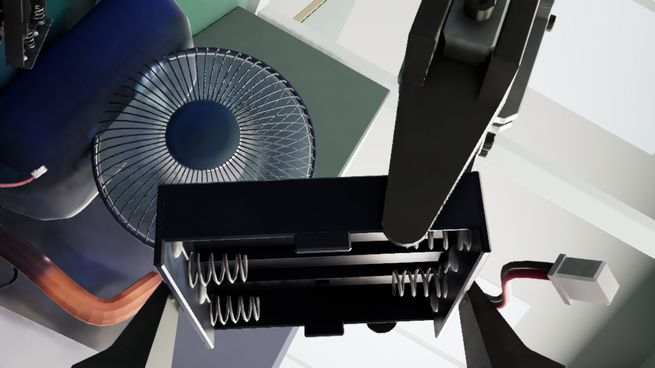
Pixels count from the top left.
- distance camera to the black battery holder at [292, 251]: 160 mm
- the orange hose at [72, 302]–the black battery holder at [292, 251] distance: 469 mm
- depth reading for the orange hose at [72, 302]: 581 mm
- the spot at [320, 26] depth beyond the spot at [66, 338]: 1404 mm
- depth of the spot at [514, 144]: 1150 mm
